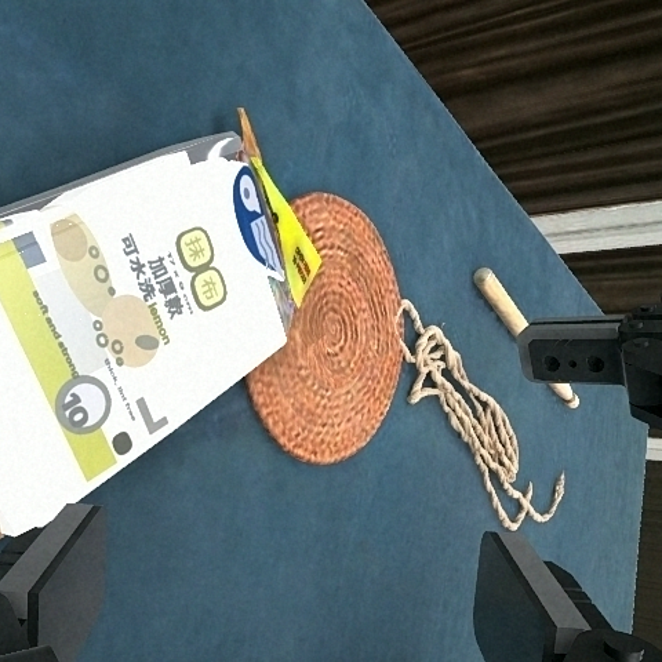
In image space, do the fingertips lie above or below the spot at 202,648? Above.
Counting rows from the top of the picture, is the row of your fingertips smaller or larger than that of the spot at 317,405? Larger.
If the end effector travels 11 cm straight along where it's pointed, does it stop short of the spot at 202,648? Yes.
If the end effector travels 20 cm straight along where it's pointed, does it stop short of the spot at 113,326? No.
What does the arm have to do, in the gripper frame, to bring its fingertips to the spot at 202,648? Left 4.7 cm, then down 13.9 cm, then forward 20.0 cm.
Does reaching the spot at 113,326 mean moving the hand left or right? Left.
